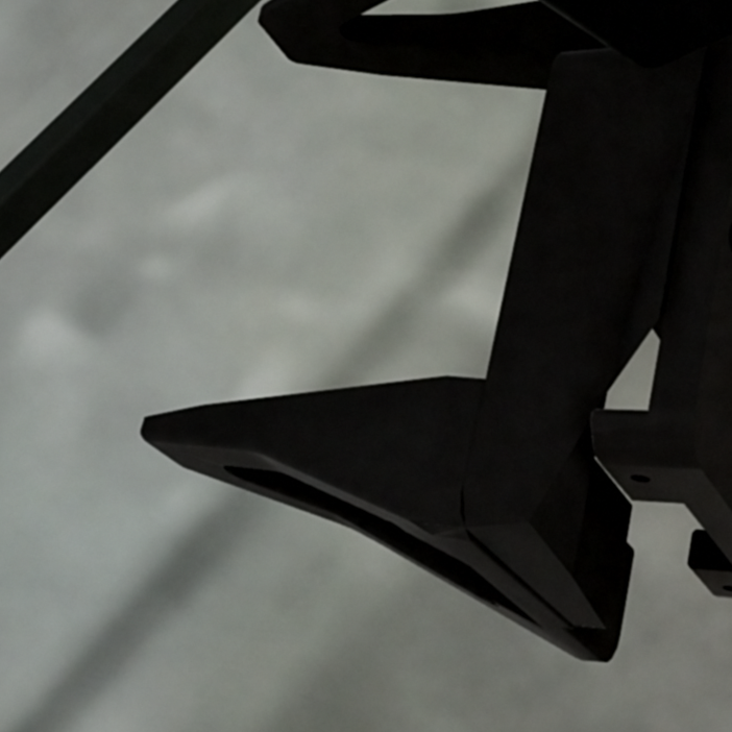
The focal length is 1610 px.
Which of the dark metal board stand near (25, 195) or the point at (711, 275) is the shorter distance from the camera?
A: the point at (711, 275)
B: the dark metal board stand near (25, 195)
A: the point at (711, 275)
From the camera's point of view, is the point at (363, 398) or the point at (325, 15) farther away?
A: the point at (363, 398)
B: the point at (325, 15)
B: the point at (325, 15)
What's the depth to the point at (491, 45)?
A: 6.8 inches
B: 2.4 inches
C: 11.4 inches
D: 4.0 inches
C: 11.4 inches
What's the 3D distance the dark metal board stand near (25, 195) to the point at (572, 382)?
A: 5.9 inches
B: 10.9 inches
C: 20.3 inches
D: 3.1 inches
C: 20.3 inches
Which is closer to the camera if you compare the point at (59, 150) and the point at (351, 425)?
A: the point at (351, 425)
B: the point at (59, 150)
A: the point at (351, 425)
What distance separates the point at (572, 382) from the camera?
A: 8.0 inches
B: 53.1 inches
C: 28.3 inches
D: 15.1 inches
A: 8.0 inches
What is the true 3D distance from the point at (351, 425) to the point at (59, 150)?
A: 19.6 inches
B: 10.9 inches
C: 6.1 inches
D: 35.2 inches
A: 19.6 inches
